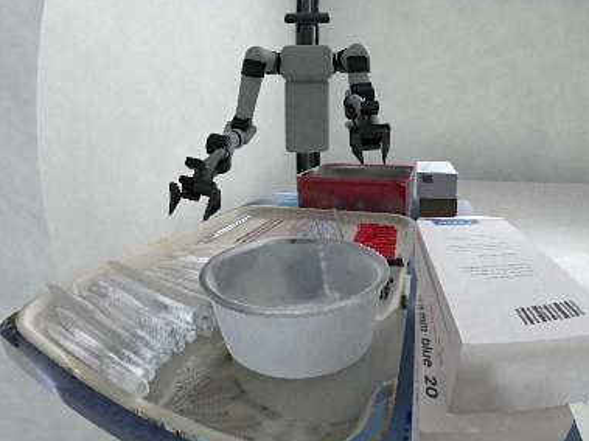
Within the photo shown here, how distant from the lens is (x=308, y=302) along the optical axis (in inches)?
10.20

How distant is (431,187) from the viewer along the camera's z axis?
0.452 meters

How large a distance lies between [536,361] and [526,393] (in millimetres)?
16

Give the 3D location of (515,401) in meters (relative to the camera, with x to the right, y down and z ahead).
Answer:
(0.075, 0.068, 0.093)

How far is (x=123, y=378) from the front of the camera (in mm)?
150

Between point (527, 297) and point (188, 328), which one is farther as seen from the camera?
point (188, 328)

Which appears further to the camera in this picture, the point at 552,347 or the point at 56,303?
the point at 56,303

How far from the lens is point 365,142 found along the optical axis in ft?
2.731

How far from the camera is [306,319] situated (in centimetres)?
16.1

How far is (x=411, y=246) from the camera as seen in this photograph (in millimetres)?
233

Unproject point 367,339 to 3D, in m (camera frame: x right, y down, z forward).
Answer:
(0.041, 0.071, 0.192)

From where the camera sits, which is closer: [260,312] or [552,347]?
[552,347]

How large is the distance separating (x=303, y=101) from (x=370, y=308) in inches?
45.69

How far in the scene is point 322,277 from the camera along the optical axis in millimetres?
258

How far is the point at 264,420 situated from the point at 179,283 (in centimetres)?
15.9

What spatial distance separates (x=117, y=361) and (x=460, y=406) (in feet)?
0.579

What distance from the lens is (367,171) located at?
24.87 inches
